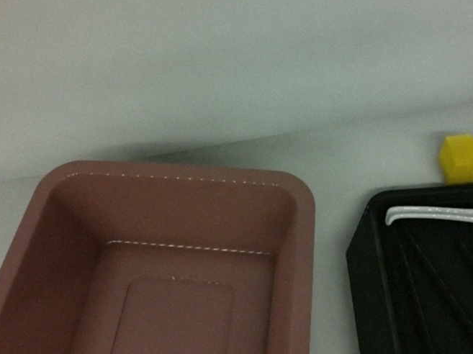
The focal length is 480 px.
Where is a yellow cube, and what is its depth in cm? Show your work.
Pixel: (460, 168)
Edges: (462, 135), (466, 182)
Size in pixels = √((466 - 462)² + (182 - 135)²) = 47 px
Real size ≈ 4.6 cm
Depth = focal length · real size / size in pixels = 480 · 4.6 / 47 = 47.0 cm
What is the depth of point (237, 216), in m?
0.410
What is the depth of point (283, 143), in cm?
50.7
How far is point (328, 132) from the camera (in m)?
0.511
